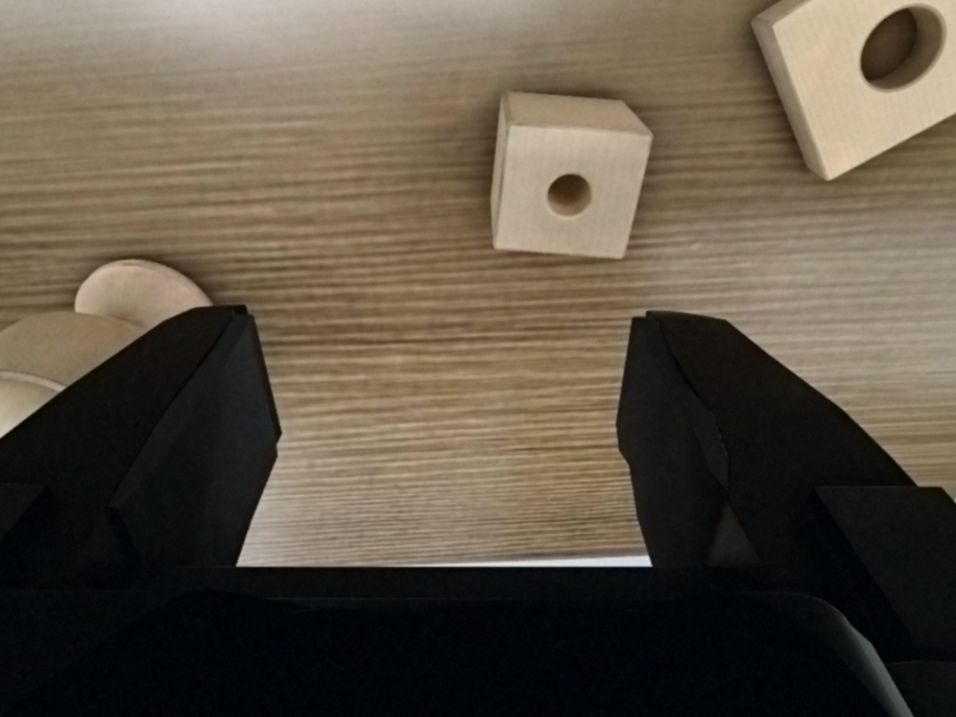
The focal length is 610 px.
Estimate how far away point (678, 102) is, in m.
0.151
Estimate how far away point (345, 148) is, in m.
0.158
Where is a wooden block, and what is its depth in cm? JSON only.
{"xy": [569, 177], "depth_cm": 15.4}
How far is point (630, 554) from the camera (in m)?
0.243
